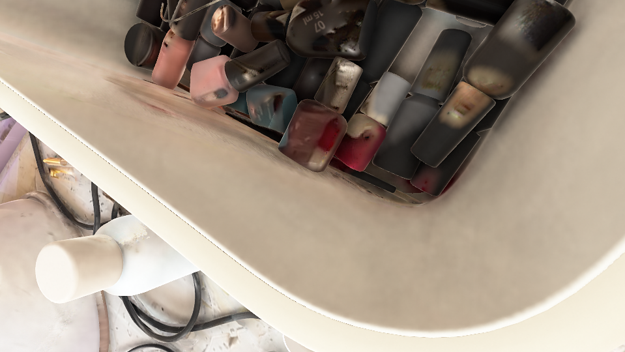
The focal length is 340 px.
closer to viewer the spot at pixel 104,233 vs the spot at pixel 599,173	The spot at pixel 599,173
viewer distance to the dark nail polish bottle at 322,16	17.4cm
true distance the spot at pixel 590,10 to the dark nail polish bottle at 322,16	10.6cm
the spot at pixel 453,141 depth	15.9cm
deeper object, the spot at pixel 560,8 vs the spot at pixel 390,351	The spot at pixel 560,8
